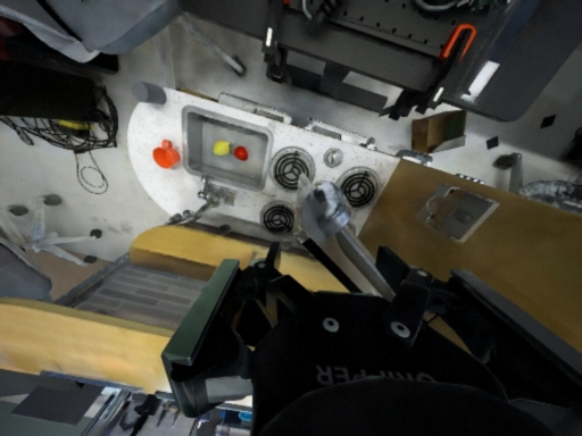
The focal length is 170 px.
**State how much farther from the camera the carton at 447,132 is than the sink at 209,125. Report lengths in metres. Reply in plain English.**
Just about 0.269 meters.

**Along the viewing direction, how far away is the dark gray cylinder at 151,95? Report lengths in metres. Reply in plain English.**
Estimated at 0.401 meters.

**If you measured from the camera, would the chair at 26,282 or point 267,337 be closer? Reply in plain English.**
Point 267,337 sits closer.

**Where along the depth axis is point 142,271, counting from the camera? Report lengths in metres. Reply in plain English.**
Depth: 0.379 meters.

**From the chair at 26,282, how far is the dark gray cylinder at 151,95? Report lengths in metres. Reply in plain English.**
About 1.615 meters apart.

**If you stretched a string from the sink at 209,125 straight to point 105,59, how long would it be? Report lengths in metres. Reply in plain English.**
Somewhere around 0.836 meters.

